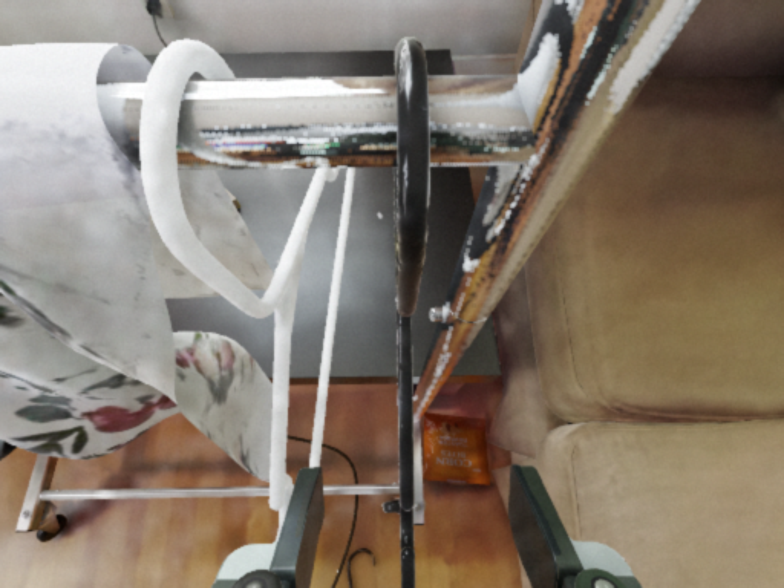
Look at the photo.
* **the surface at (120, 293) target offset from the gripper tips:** Left by 10.3 cm; up by 6.2 cm; forward by 1.9 cm
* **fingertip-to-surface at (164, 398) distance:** 23.9 cm
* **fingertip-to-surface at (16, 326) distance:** 19.6 cm
